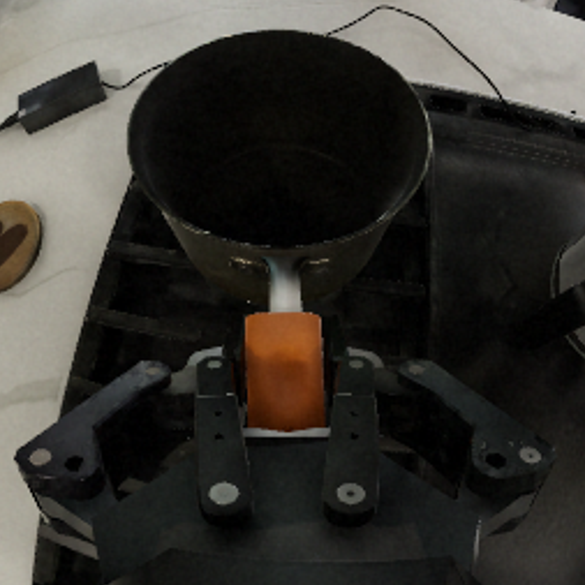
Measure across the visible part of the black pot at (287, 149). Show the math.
Real size: about 14.0 cm
Edge pixels: (132, 168), (367, 261)
Size in the image = sqrt((367 - 132)^2 + (261 - 168)^2) = 253 px
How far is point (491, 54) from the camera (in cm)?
48.8
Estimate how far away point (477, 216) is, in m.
0.337
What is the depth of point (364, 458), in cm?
8.4
